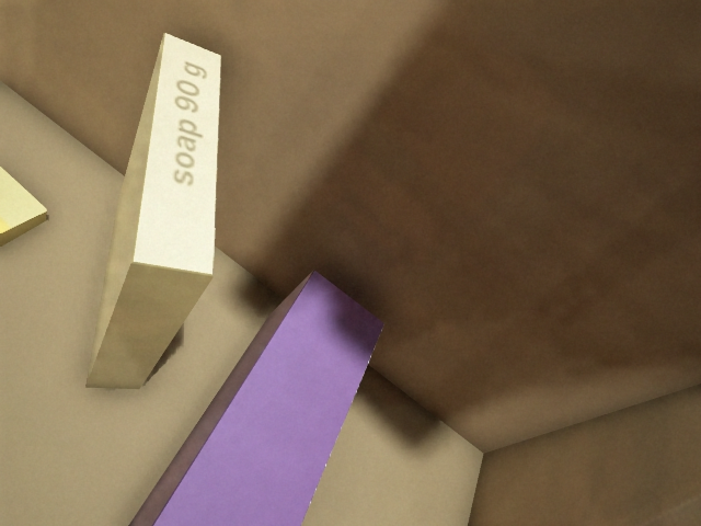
the point at [116, 151] vs the beige slim box at pixel [167, 214] farther ... The point at [116, 151]
farthest of the point at [514, 89] and the point at [110, 372] ... The point at [110, 372]
direct distance the purple box at pixel [321, 343]–the beige slim box at pixel [167, 214] ... 3.2 inches
excess range of the point at [481, 391] relative to the point at [382, 183] ... 2.0 inches
